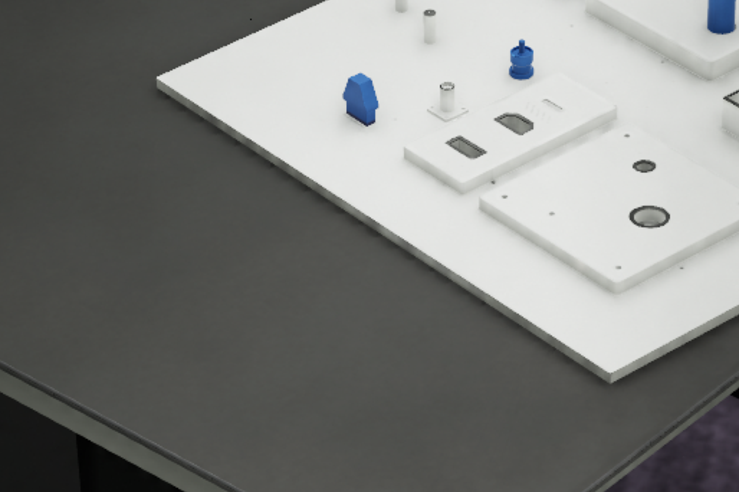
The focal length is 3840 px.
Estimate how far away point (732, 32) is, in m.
2.202
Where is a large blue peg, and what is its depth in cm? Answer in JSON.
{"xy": [726, 2], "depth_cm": 218.9}
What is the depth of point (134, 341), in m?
2.013
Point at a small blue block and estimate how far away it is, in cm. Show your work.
Position in the image: (365, 98)
Opposite edges: (353, 76), (368, 126)
Apparent size = √((368 - 353)² + (126 - 76)²) = 52 px
True size ≈ 3.0 cm
Distance from the camera = focal length × true size / apparent size = 3840 × 3.0 / 52 = 221.5 cm
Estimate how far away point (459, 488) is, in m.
1.901
